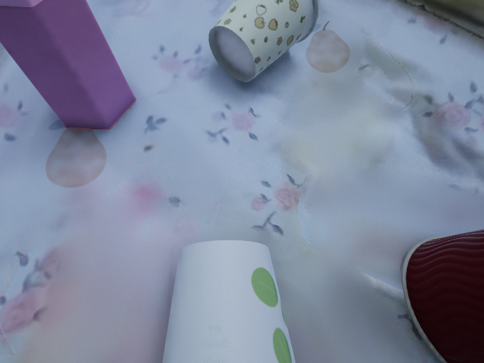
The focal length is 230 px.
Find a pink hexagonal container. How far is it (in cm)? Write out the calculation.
Pixel: (59, 68)
Endpoints: (13, 59), (93, 14)
Size in pixels = sqrt((93 - 13)**2 + (59 - 14)**2) = 92 px
Actual size ~ 5.3 cm
Depth = focal length * actual size / size in pixels = 230 * 5.3 / 92 = 13.2 cm
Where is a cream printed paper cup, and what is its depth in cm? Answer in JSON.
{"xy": [243, 36], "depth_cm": 17.0}
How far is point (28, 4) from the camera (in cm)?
10.8
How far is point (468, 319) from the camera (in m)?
0.111
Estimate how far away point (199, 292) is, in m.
0.100
